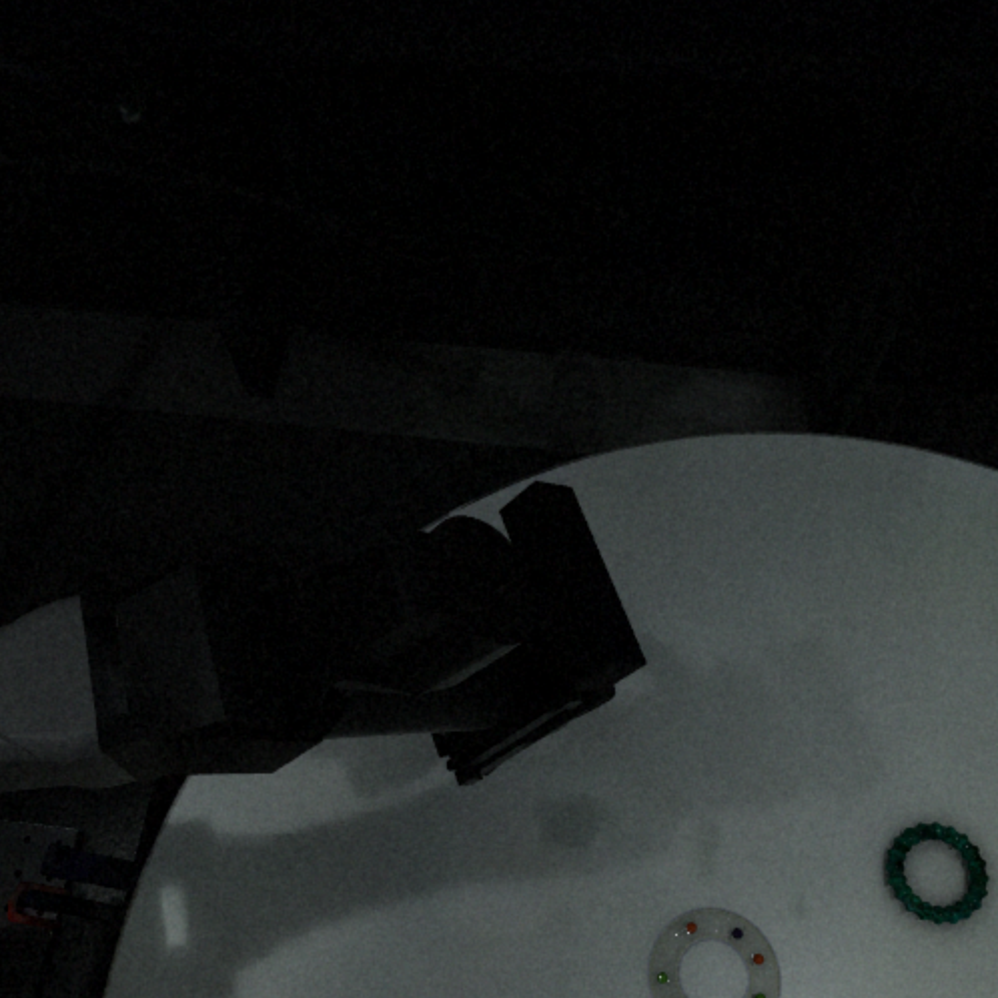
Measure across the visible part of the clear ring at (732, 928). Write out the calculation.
Physical size ≈ 8.2 cm
Opposite edges: (647, 976), (781, 976)
Size in the image = 781 − 647 = 134 px
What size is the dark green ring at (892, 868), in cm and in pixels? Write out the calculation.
Physical size ≈ 6.2 cm
Opposite edges: (901, 903), (971, 843)
Size in the image = √((971 − 901)² + (903 − 843)²) = 92 px
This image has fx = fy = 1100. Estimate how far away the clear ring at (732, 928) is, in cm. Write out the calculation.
Distance from the camera = focal length × physical size / size in the image = 1100 × 8.2 / 134 = 67.3 cm
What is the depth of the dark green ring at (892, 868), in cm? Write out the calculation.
Distance from the camera = focal length × physical size / size in the image = 1100 × 6.2 / 92 = 74.1 cm
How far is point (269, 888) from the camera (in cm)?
73.2
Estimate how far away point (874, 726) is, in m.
0.759
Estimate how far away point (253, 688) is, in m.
0.412
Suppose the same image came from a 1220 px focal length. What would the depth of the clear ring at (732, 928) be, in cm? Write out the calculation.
Distance from the camera = focal length × physical size / size in the image = 1220 × 8.2 / 134 = 74.7 cm
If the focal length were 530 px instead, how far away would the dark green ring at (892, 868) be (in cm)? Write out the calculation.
Distance from the camera = focal length × physical size / size in the image = 530 × 6.2 / 92 = 35.7 cm
